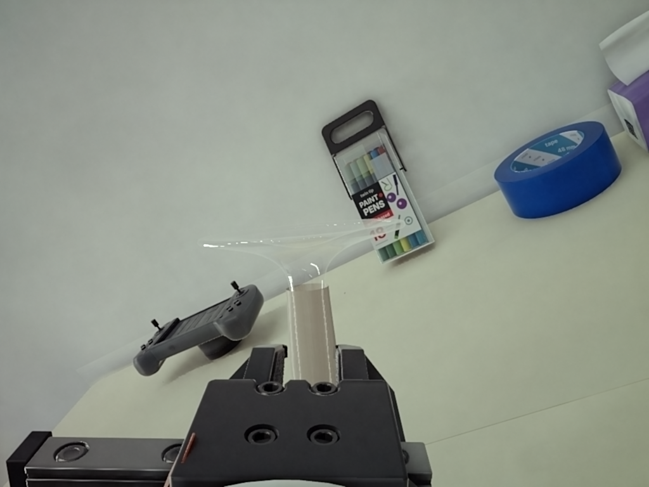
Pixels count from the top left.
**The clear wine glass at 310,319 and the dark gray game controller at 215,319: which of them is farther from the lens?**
dark gray game controller

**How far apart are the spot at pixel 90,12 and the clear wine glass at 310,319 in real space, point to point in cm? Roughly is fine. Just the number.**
70

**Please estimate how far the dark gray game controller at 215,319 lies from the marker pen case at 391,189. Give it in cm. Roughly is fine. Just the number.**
28

